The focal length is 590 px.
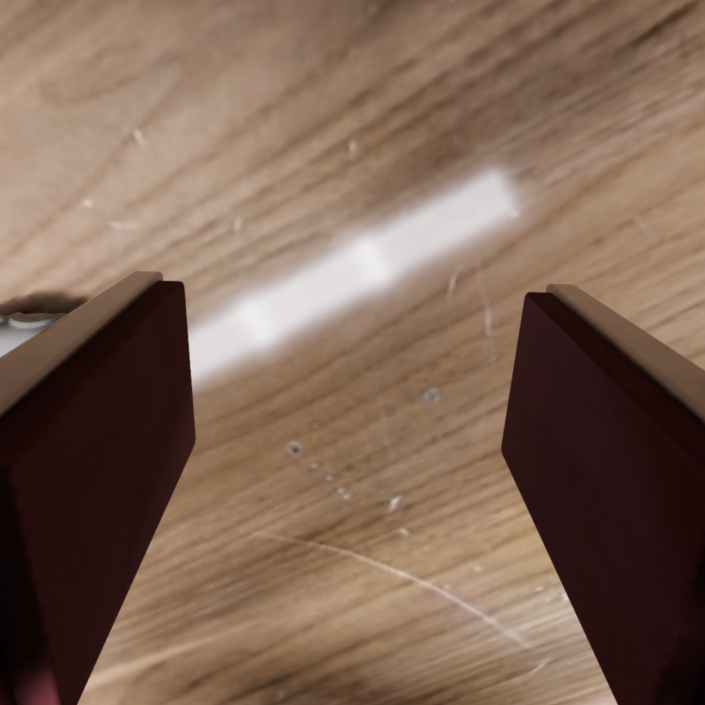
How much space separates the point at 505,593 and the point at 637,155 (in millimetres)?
146

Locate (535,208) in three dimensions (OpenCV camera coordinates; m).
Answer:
(0.047, -0.037, 0.152)

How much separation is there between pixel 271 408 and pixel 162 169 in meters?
0.073

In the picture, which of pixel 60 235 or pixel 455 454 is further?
pixel 455 454

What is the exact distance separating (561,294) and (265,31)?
10.4 cm

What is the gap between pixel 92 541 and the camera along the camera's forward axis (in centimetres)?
4.7

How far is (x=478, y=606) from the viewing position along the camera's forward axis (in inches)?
8.18

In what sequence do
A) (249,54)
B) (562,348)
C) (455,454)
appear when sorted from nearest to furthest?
(562,348) → (249,54) → (455,454)

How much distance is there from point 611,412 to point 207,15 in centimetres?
13.0

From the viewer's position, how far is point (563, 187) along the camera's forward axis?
150 millimetres

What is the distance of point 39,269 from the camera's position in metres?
0.157

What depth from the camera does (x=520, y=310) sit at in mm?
163

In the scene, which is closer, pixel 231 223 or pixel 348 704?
pixel 231 223

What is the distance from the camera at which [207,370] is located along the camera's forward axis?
17.0 cm

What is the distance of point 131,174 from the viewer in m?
0.148

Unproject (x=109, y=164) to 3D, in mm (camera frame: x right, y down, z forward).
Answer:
(-61, -47, 147)

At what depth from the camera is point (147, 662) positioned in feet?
0.715

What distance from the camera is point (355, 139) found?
145mm

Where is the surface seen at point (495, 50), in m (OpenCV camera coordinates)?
(0.033, -0.070, 0.138)

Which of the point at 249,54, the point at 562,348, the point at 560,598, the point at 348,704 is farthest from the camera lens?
the point at 348,704

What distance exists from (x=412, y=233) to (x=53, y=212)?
0.094m

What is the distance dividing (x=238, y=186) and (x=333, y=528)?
0.368ft

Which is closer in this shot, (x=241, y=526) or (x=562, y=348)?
(x=562, y=348)
